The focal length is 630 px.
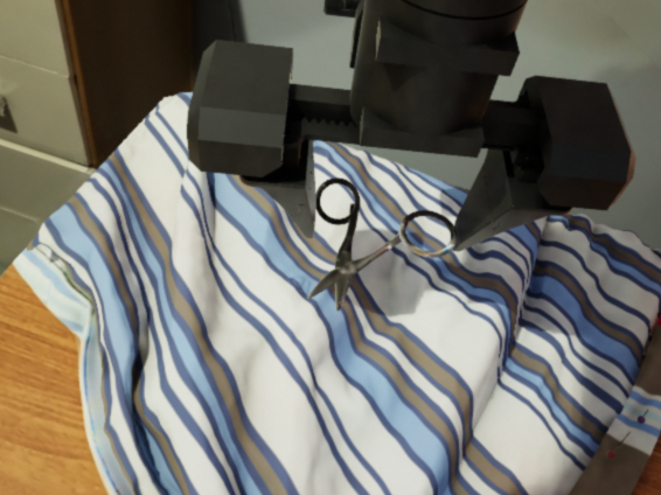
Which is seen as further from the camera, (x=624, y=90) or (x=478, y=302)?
(x=624, y=90)

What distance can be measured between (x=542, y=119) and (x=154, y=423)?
249 millimetres

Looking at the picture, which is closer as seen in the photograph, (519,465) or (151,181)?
(519,465)

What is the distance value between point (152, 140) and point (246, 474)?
294 millimetres

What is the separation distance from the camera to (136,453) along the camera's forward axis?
338 millimetres

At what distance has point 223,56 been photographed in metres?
0.267

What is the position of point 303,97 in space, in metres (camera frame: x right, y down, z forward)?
(-0.012, -0.063, 0.265)

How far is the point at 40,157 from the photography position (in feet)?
3.446

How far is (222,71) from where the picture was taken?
0.855 feet

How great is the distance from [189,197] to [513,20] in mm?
286

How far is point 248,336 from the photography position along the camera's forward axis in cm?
37.6

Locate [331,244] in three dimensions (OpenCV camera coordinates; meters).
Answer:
(0.000, -0.002, 0.454)

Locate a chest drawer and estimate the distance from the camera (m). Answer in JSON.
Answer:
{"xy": [22, 86], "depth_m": 0.961}

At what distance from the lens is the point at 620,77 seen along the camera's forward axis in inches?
41.32

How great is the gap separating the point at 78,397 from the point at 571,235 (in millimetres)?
367

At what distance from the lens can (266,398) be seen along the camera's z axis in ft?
1.178

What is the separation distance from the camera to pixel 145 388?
0.354 metres

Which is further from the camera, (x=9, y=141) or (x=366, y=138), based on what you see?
(x=9, y=141)

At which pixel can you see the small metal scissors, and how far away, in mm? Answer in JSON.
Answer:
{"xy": [345, 256], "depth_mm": 328}
